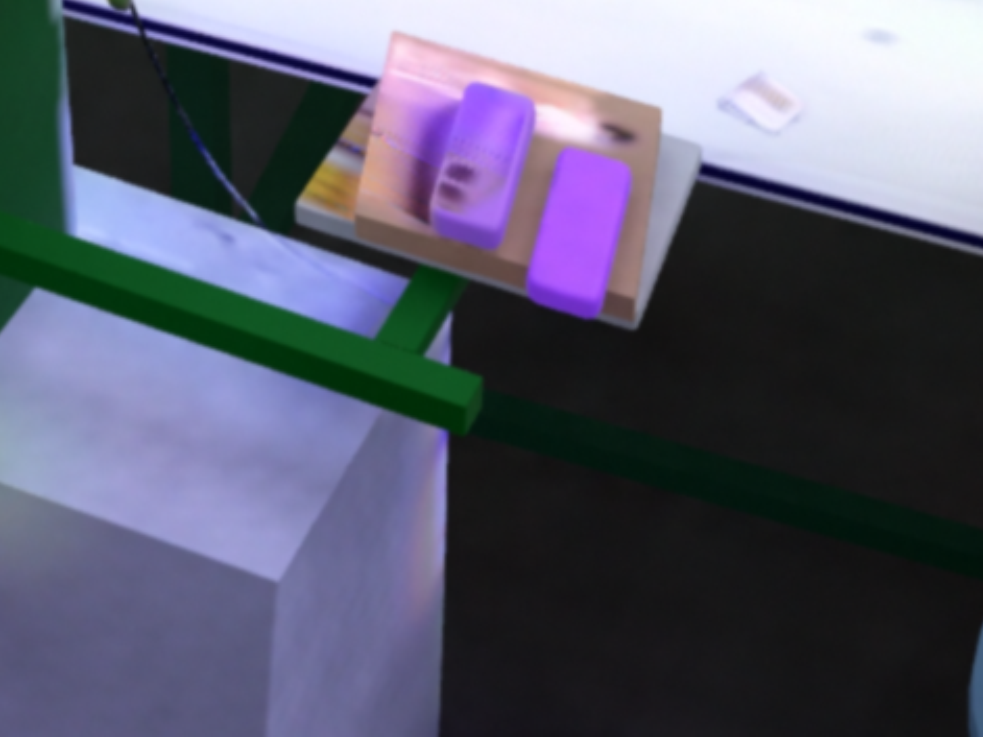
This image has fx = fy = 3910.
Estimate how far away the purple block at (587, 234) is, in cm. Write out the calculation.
Real size ≈ 5.2 cm
Edges: (540, 223), (617, 242)
Apparent size = √((617 − 540)² + (242 − 223)²) = 79 px
Distance = focal length × real size / apparent size = 3910 × 5.2 / 79 = 257.4 cm
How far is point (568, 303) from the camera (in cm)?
255.3
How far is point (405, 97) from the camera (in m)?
2.69
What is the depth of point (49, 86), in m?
2.74
